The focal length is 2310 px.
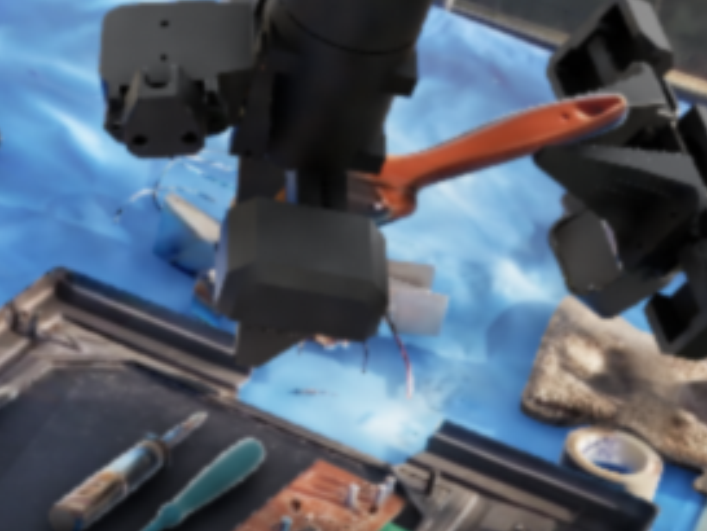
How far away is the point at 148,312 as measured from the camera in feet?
4.21

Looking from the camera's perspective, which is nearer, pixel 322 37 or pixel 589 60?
pixel 322 37

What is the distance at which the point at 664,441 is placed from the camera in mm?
1297

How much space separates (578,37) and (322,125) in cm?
30.6

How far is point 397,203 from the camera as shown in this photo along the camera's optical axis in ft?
3.38

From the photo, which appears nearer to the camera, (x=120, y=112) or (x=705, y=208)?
(x=120, y=112)

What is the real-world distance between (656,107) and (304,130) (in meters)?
0.26

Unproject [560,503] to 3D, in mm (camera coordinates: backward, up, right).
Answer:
(-1219, -126, 109)

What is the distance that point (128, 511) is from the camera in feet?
3.71

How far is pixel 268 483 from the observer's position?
3.869ft

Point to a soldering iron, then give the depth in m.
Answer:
(159, 454), 1.153 m

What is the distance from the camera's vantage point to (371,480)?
3.947 ft

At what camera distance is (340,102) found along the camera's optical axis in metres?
0.86

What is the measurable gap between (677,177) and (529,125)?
0.237 feet

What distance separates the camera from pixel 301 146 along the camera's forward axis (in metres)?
0.88

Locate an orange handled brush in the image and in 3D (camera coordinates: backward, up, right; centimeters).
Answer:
(451, 159), at (-103.6, 4.8, 4.4)

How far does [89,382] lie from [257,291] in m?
0.41

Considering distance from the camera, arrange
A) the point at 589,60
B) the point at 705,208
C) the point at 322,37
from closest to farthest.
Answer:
the point at 322,37 → the point at 705,208 → the point at 589,60

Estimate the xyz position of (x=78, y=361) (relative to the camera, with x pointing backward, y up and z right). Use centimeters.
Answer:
(-123.8, -5.1, -14.6)
